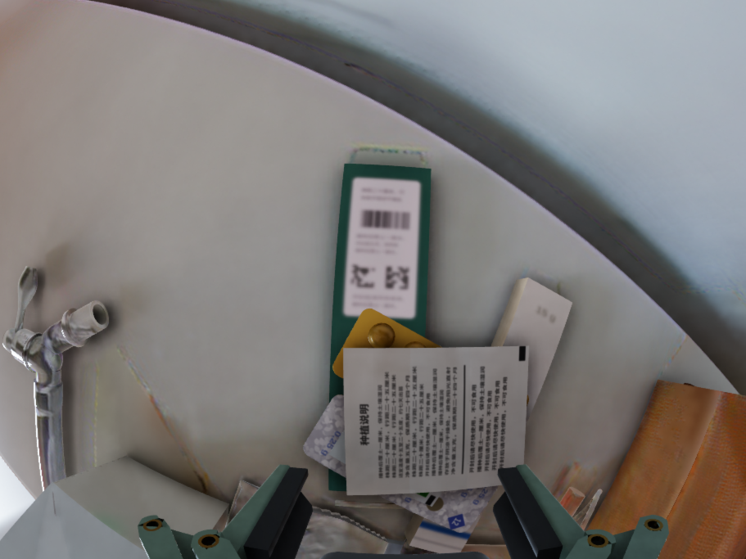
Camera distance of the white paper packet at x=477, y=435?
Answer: Approximately 17.8 centimetres
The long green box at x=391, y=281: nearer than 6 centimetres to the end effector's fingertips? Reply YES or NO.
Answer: NO
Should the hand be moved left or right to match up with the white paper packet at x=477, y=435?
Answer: Right
